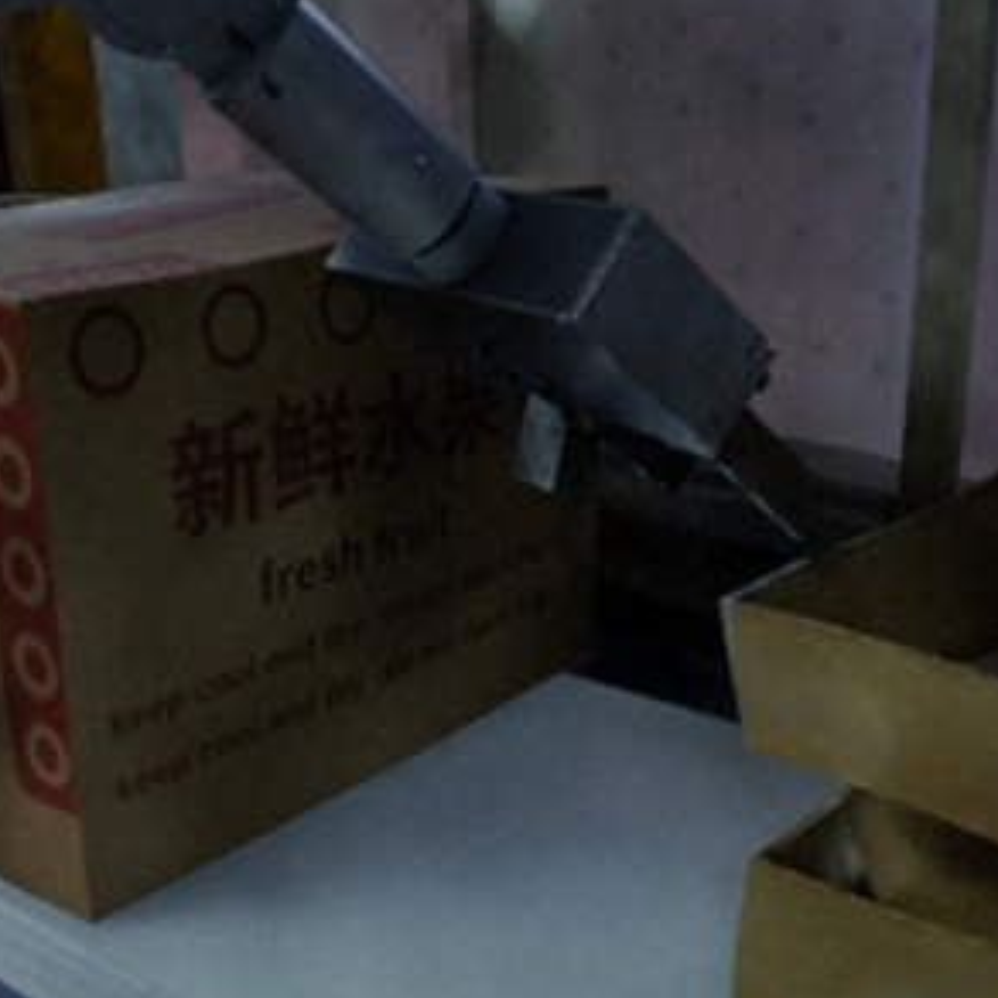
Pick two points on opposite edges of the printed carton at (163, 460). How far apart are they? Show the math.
Actual span ≈ 37.5 cm
Edges: (105, 191), (246, 843)
Span in pixels = √((246 − 105)² + (843 − 191)²) = 667 px
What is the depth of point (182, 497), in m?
0.724
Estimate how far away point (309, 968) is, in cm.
71.4
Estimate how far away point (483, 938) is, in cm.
73.6
